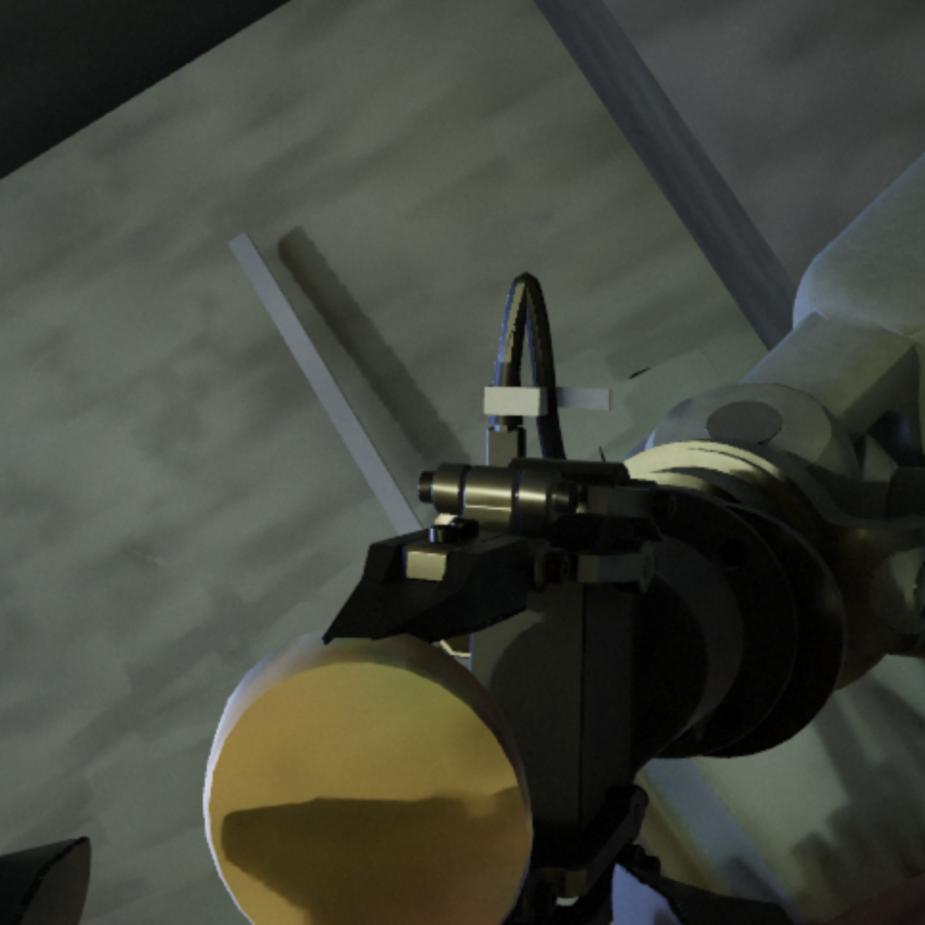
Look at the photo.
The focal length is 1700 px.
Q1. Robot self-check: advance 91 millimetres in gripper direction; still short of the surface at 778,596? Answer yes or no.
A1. Yes

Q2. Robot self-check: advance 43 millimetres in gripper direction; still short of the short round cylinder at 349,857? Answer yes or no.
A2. No

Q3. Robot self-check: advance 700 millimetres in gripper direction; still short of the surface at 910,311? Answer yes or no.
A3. No

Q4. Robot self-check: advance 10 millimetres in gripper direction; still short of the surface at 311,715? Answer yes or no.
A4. Yes

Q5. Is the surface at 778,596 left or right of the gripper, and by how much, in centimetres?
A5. Right: 10.5 centimetres

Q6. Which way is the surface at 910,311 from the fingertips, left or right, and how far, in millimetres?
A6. Right: 180 millimetres

